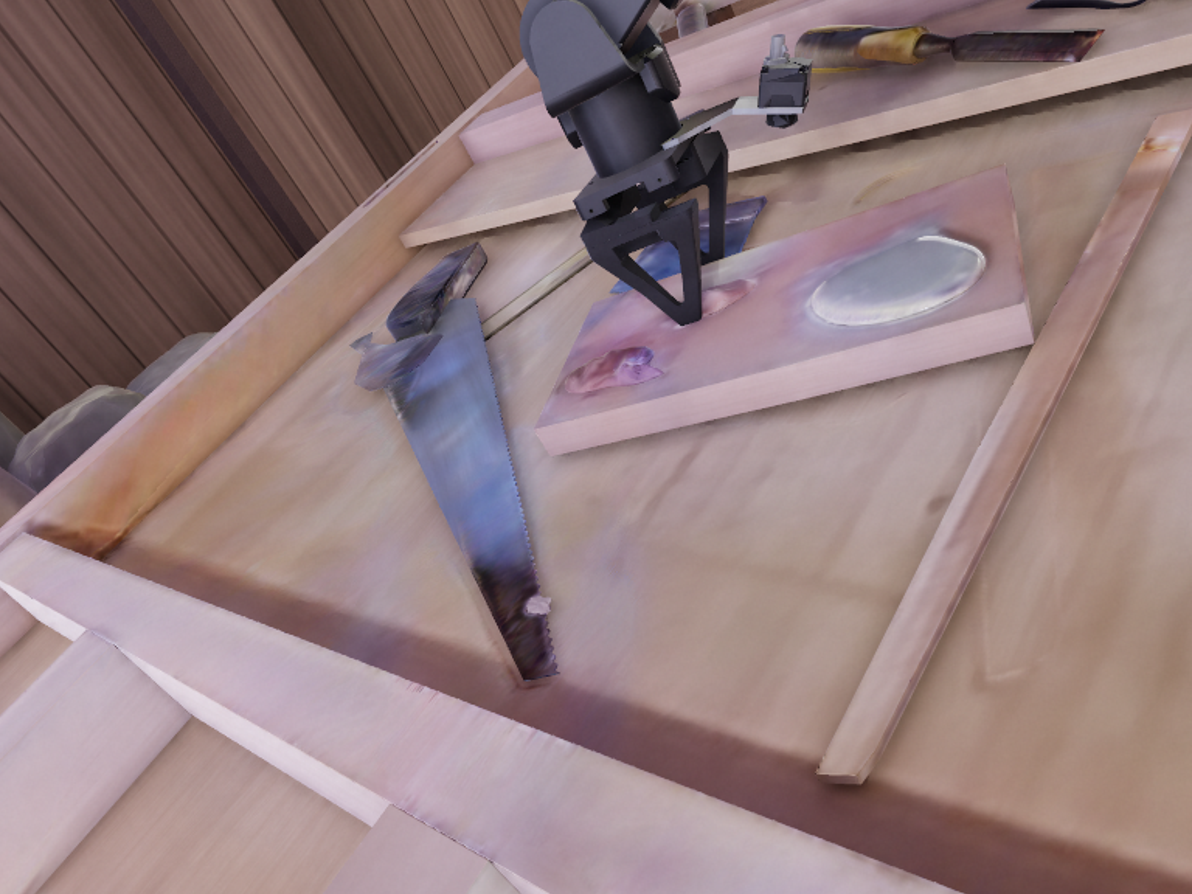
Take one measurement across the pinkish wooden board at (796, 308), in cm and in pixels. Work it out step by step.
True span ~ 26.8 cm
Edge pixels: (563, 367), (1020, 252)
Span in the image = sqrt((1020 - 563)**2 + (367 - 252)**2) = 471 px
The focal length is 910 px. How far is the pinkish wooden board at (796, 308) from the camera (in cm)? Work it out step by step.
Depth = focal length * true span / span in the image = 910 * 26.8 / 471 = 51.8 cm
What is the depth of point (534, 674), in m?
0.449
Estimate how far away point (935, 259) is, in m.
0.474
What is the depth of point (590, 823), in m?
0.281
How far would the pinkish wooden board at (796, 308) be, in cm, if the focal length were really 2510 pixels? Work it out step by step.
Depth = focal length * true span / span in the image = 2510 * 26.8 / 471 = 142.8 cm
